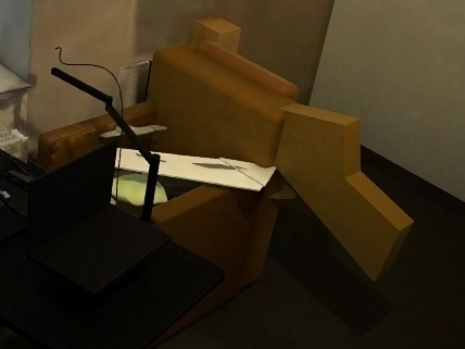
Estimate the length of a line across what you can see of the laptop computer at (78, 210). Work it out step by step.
Actual size ≈ 35.1 cm
Opposite edges: (55, 168), (116, 280)
Size in pixels = √((116 − 55)² + (280 − 168)²) = 128 px
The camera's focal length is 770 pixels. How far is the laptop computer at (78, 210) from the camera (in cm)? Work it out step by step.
Depth = focal length × actual size / size in pixels = 770 × 35.1 / 128 = 211.1 cm
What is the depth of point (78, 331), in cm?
208.6
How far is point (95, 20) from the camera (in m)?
3.312
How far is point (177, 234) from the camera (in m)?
2.833
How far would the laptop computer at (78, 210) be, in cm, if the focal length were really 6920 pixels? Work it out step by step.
Depth = focal length × actual size / size in pixels = 6920 × 35.1 / 128 = 1897.6 cm
